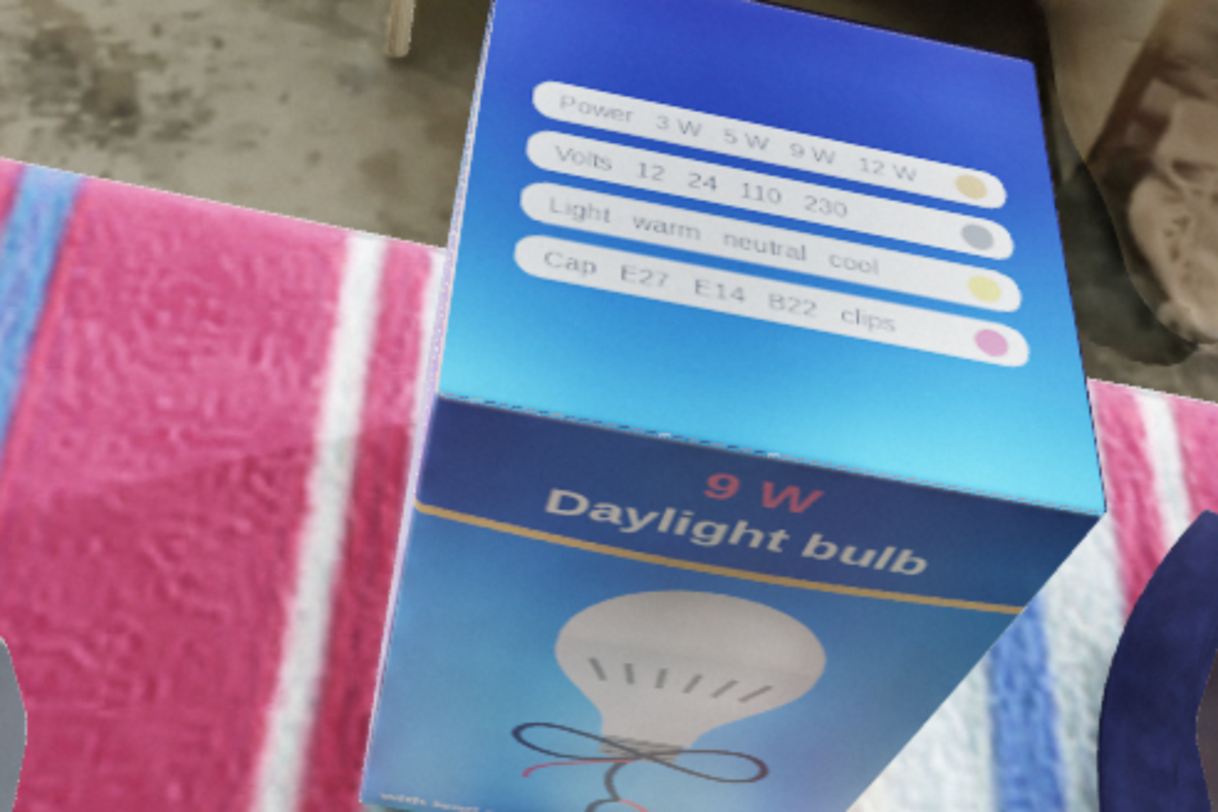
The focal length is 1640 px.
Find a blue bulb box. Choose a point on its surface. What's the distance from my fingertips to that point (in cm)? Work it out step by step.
Where the fingertips would meet: pixel (611, 686), depth ≈ 11.9 cm
Blue bulb box: pixel (763, 531), depth ≈ 17.3 cm
Ahead = object depth − fingertip depth = 17.3 − 11.9 = 5.4 cm
Right of the fingertips ≈ 1.7 cm
Down from the fingertips ≈ -0.6 cm
Total distance = √(ahead² + right² + down²) = √(5.4² + 1.7² + (-0.6)²) = 5.7 cm
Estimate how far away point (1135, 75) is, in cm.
141.8
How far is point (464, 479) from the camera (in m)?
0.170
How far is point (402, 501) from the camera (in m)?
0.278
